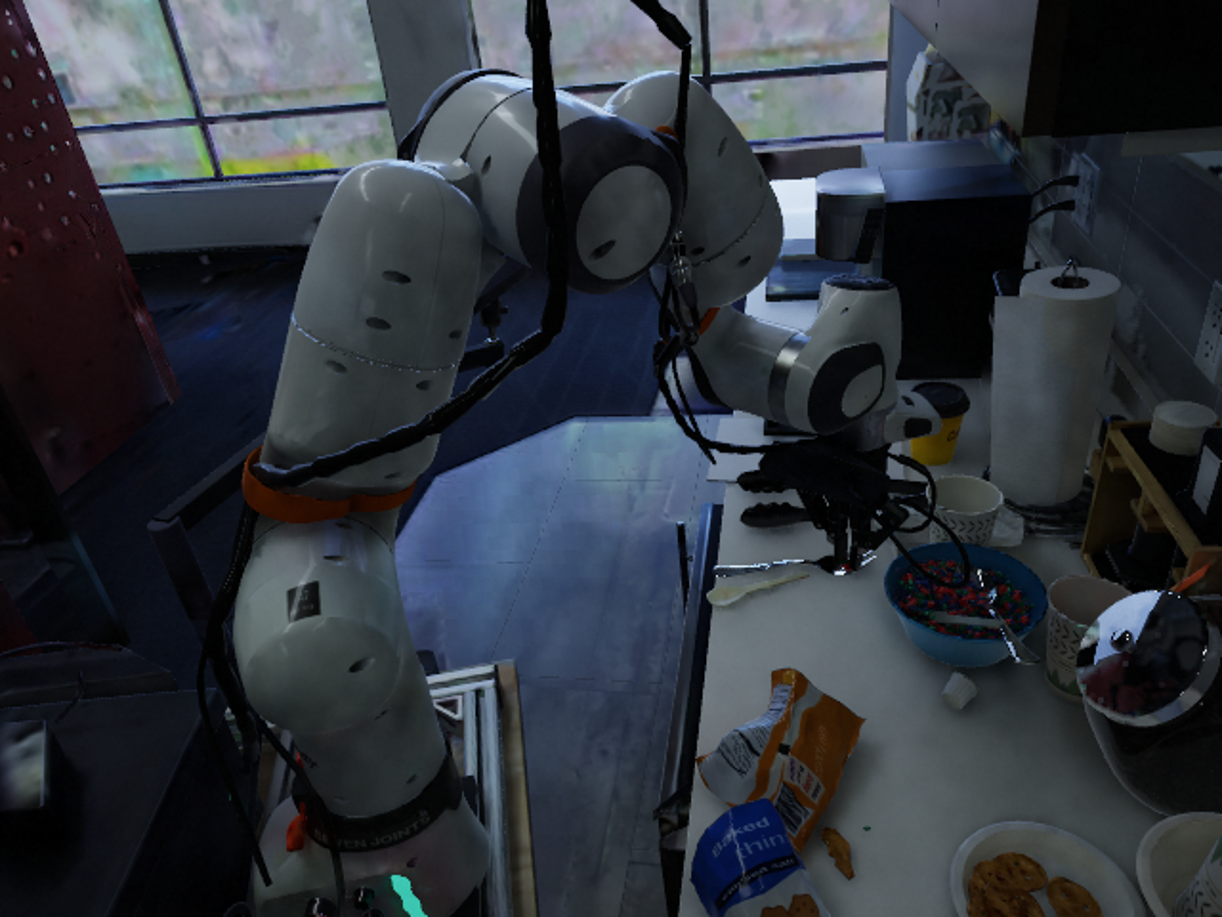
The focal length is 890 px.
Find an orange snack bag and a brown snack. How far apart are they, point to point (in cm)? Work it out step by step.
Orange snack bag: at (783, 749), depth: about 85.8 cm
Brown snack: at (1035, 872), depth: about 78.3 cm
Gap across the image: about 22.3 cm
Depth gap = 85.8 - 78.3 = 7.5 cm
Straight-line distance = sqrt(gap across the image^2 + depth gap^2) = sqrt(22.3^2 + 7.5^2) = 23.5 cm
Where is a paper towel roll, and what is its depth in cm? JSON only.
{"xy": [1045, 379], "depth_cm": 110.9}
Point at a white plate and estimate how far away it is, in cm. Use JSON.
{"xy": [1112, 885], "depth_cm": 76.1}
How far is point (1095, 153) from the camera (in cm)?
151.2
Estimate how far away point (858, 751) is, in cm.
92.1
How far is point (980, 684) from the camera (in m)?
0.979
